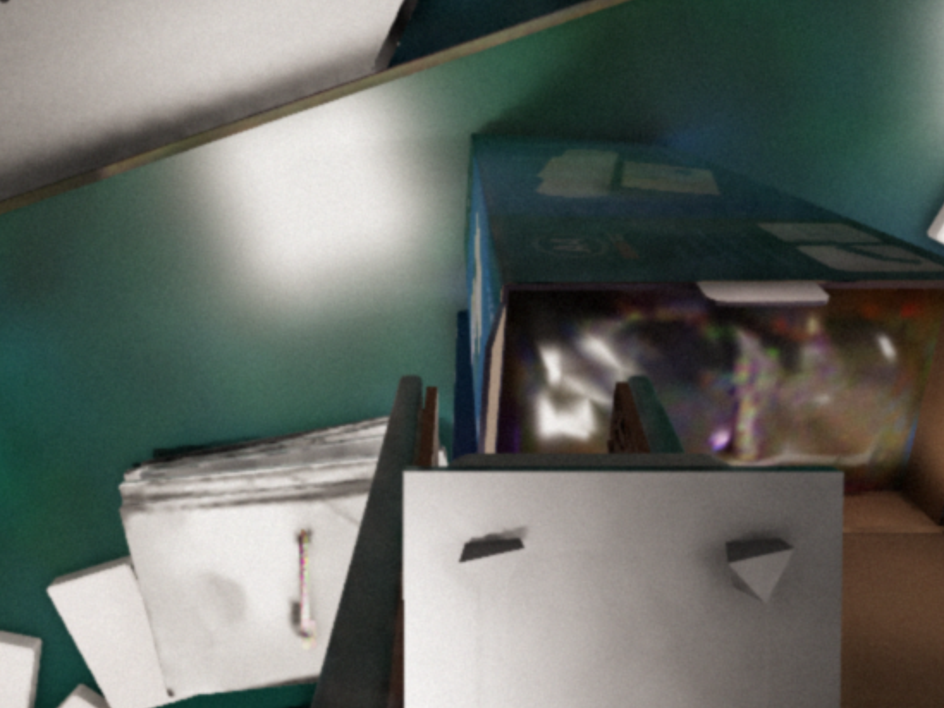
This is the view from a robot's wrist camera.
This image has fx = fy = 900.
the spot at (329, 243) distance (gripper tips) = 43.6 cm.
left or right from the gripper to the spot at (874, 646) = Right.
tool tip to the spot at (678, 19) = 44.9 cm.
the spot at (874, 646) approach depth from the jaw tips = 0.9 cm.
